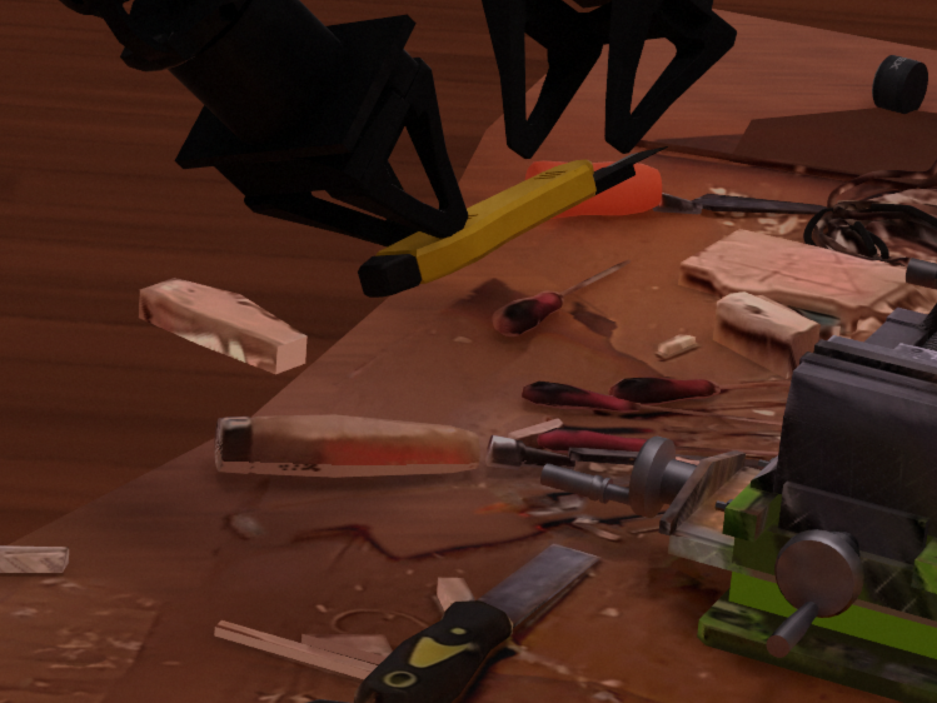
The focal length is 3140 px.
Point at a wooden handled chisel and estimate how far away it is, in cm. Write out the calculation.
Pixel: (408, 443)
Edges: (214, 445), (479, 445)
Size in pixels = 479 − 214 = 265 px
True size ≈ 12.5 cm
Depth = focal length × true size / size in pixels = 3140 × 12.5 / 265 = 148.1 cm
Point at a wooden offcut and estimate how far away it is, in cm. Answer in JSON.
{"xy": [233, 328], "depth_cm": 158.5}
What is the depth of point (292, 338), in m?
1.58
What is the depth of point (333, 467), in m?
1.45
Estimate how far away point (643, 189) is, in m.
1.81
